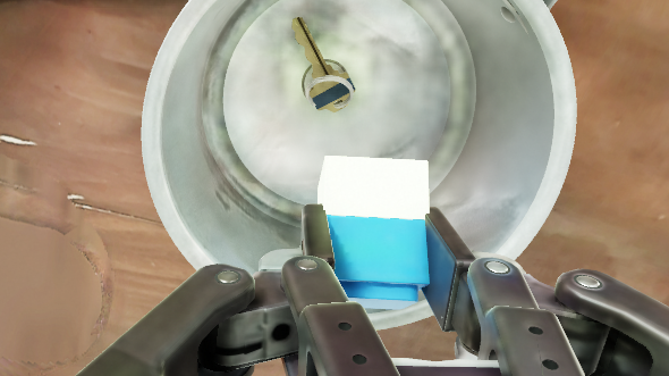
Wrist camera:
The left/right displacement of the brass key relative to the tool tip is 0.3 centimeters to the left.
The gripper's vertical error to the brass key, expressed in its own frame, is 2.7 centimeters up.
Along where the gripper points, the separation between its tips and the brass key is 10.2 centimeters.
